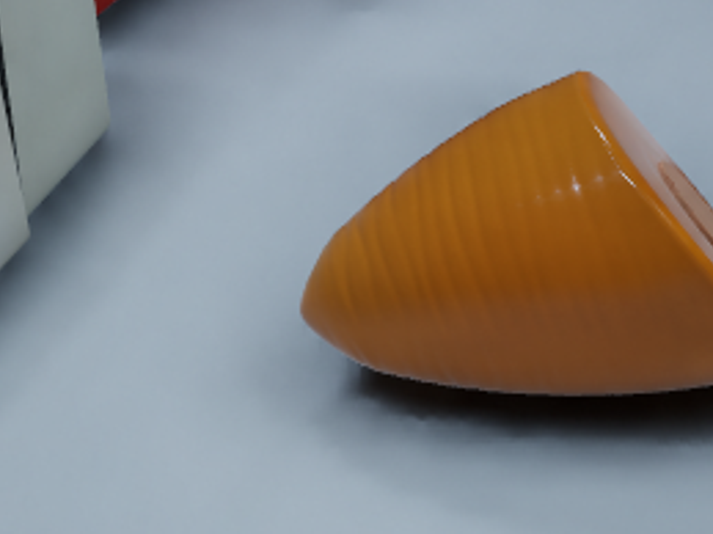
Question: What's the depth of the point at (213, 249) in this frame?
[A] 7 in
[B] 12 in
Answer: B

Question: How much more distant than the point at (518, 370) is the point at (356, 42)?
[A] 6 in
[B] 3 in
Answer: B

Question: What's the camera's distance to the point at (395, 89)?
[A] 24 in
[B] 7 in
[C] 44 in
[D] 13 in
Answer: D

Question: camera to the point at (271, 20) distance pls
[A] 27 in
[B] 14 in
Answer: B

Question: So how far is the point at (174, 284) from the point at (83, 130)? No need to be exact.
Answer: 1 in

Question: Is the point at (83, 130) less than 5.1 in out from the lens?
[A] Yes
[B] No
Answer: B

